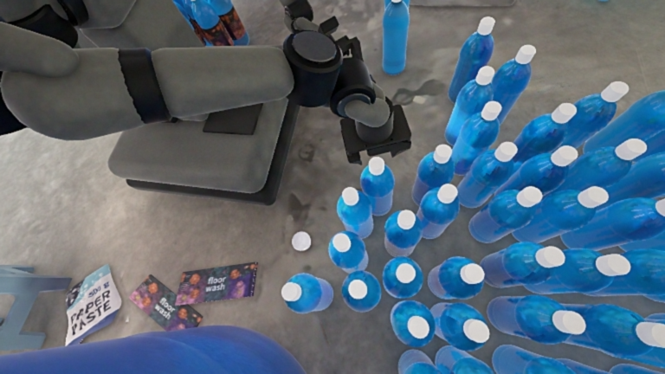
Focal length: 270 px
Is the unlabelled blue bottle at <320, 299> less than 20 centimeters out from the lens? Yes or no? No.
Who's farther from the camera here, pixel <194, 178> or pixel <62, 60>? Pixel <194, 178>.
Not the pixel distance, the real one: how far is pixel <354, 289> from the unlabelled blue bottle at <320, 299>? 12.4 centimeters.
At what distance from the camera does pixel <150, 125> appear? 78.1 centimeters.
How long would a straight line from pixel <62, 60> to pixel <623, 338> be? 73.9 centimeters.
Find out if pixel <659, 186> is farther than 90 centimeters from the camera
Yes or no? No.
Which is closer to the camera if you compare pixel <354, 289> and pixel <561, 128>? Pixel <354, 289>.
